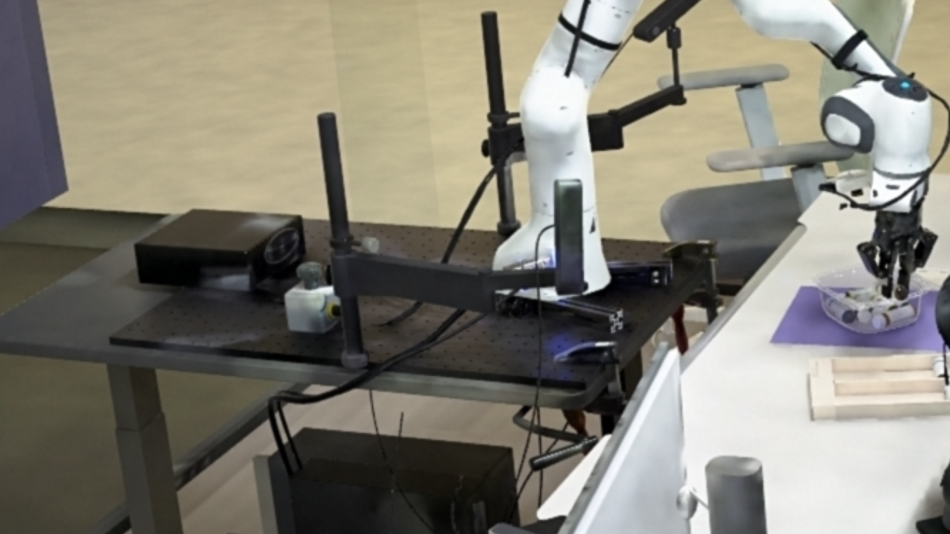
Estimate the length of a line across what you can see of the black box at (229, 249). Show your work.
Actual span ≈ 31.5 cm
Endpoints: (134, 244), (303, 254)
Span in pixels = sqrt((303 - 134)^2 + (254 - 244)^2) = 169 px
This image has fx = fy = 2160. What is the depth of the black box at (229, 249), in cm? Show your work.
Depth = focal length * actual span / span in pixels = 2160 * 31.5 / 169 = 402.6 cm
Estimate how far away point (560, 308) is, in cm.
364.1
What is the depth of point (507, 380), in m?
3.451
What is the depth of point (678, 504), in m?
2.421
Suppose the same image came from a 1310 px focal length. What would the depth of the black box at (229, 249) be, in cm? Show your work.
Depth = focal length * actual span / span in pixels = 1310 * 31.5 / 169 = 244.2 cm
